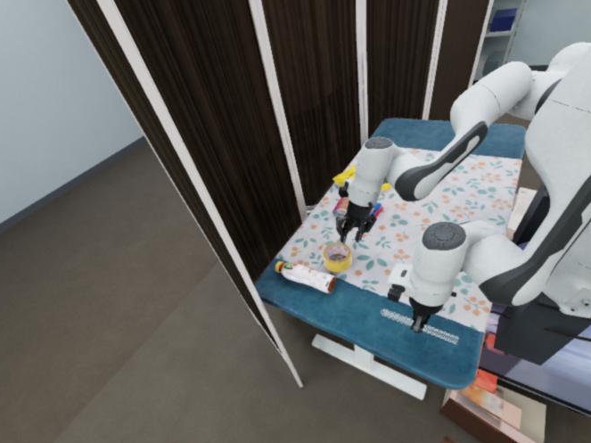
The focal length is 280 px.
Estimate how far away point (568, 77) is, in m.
0.384
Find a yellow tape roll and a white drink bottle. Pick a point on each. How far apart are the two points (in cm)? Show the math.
Yellow tape roll: pixel (339, 267), depth ≈ 96.4 cm
White drink bottle: pixel (306, 274), depth ≈ 93.2 cm
Gap in the image plane ≈ 11.7 cm
Depth gap = 96.4 - 93.2 = 3.2 cm
Straight-line distance = √(gap in the image plane² + depth gap²) = √(11.7² + 3.2²) = 12.1 cm
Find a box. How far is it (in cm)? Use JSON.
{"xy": [499, 408], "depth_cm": 106.4}
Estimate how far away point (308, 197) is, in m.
2.082
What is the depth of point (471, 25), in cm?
172.2
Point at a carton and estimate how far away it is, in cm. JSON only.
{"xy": [467, 413], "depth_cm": 109.1}
